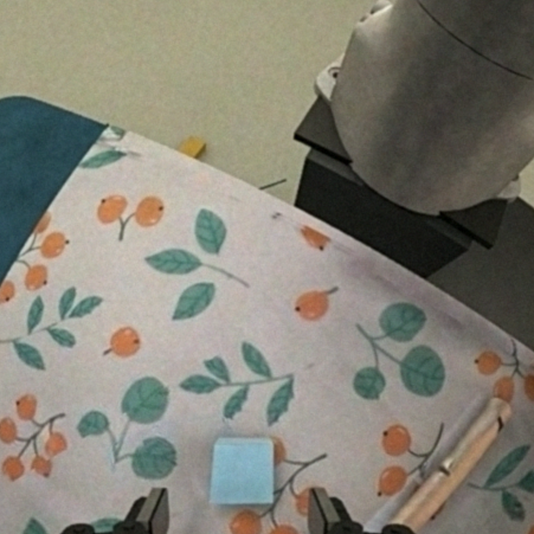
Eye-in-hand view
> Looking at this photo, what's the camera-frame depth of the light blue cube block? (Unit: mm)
224
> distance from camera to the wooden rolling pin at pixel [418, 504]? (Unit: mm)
237
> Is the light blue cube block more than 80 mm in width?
no
